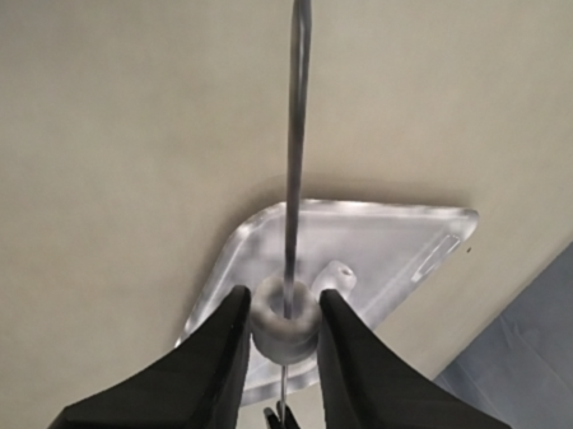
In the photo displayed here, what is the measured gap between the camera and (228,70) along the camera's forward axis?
11.8 centimetres

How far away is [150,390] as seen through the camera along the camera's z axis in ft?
0.196

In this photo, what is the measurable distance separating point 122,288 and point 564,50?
24.2 cm

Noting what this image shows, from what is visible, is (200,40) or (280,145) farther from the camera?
(280,145)

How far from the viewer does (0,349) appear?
0.166 m

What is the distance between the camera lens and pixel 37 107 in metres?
0.100

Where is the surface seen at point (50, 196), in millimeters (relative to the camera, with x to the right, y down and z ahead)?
(-81, -6, 122)

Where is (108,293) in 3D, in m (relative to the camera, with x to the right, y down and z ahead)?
(-0.085, 0.037, 0.170)

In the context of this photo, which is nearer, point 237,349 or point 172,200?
point 237,349

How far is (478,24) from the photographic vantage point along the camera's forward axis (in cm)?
15.0

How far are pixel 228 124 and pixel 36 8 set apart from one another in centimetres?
6.4

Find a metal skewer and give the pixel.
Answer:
[299, 14]

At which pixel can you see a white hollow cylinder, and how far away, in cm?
[288,350], 10.0 cm

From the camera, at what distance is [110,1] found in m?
0.091

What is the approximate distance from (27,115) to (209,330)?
3.16 inches

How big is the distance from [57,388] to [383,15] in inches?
10.07

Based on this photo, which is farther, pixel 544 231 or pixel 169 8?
pixel 544 231

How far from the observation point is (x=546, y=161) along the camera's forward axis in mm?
268

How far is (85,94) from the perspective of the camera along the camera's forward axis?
0.104m
